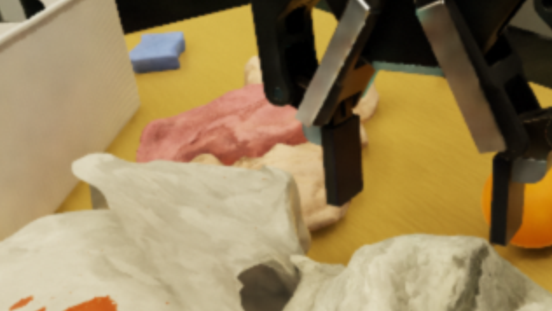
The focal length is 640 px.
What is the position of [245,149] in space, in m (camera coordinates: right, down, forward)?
(-0.023, -0.004, 0.580)

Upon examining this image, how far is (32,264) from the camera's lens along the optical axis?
0.333m

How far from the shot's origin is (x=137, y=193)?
370mm

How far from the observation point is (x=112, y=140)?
73.3 centimetres

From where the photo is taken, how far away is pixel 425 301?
0.917 feet

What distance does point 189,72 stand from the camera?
90.9 centimetres

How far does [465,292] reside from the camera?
27.8 cm

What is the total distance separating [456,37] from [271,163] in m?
0.347

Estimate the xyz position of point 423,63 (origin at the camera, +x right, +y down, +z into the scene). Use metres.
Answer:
(0.055, -0.033, 0.231)

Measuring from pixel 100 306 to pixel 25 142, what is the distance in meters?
0.334

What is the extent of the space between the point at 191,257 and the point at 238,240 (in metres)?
0.044

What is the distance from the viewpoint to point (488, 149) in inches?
8.44

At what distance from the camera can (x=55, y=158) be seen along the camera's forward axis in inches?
24.32
